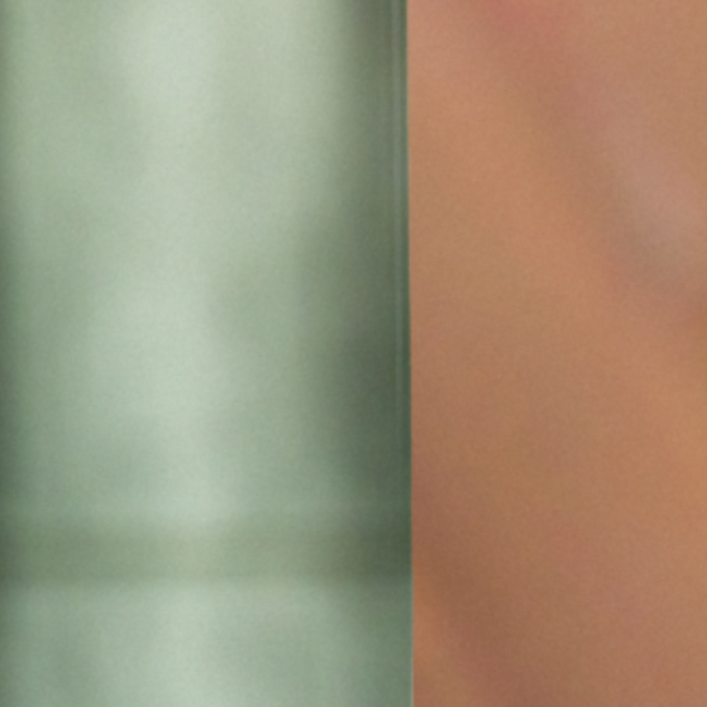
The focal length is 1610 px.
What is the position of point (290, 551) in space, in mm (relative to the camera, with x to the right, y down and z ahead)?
(-3, 9, 70)

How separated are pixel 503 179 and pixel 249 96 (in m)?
0.056

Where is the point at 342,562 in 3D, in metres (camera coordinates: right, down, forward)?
(0.000, 0.009, 0.070)

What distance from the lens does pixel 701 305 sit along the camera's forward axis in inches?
4.86

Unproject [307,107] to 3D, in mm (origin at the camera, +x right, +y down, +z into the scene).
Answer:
(-2, -10, 69)

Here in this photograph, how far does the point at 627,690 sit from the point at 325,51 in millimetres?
73

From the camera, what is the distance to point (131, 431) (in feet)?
0.228

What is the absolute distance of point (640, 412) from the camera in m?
0.124

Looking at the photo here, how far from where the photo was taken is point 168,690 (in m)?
0.070

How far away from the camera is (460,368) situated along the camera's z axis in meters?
0.124

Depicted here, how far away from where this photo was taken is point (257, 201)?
0.069 m

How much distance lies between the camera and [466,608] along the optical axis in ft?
0.410

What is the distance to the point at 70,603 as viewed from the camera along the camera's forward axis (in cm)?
7.0

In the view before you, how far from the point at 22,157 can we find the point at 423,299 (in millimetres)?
58

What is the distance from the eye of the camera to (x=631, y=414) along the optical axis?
0.124 m
